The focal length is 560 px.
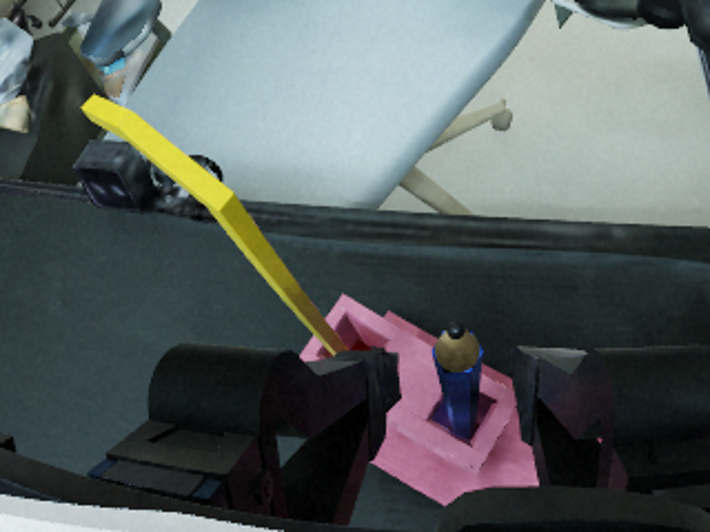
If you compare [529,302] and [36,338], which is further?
[36,338]

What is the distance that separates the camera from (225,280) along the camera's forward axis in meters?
0.35

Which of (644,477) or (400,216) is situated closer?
(644,477)

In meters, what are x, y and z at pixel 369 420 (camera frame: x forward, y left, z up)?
(0.128, -0.002, -0.036)

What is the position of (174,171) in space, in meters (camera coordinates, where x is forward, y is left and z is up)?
(0.109, 0.037, 0.018)

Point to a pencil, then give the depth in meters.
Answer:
[455, 389], 0.135 meters

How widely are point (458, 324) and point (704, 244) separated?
0.28m

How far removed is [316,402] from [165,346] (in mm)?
273

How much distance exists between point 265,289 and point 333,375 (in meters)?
0.25

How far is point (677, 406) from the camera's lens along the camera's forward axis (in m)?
0.07

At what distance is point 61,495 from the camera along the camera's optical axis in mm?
59

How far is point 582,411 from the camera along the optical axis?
3.22 inches

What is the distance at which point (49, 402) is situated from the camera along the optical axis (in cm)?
34.3

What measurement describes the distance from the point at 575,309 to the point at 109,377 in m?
0.30

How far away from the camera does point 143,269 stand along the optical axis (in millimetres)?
370

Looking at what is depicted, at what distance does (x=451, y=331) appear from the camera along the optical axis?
103mm

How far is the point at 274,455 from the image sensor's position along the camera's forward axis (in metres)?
0.08

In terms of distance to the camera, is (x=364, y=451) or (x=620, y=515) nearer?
(x=620, y=515)
